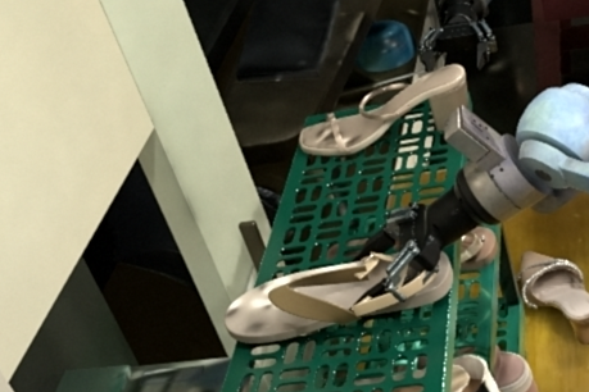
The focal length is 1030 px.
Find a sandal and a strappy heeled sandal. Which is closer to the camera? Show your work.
Sandal: pixel (288, 309), depth: about 107.1 cm
Strappy heeled sandal: pixel (322, 137), depth: about 143.2 cm
Compare the depths: 107.1 < 143.2
Closer to the camera: sandal
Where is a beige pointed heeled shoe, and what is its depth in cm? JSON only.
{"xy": [548, 285], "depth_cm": 175.2}
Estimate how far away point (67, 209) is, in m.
1.013
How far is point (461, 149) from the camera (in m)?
1.008
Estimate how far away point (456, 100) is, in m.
1.359
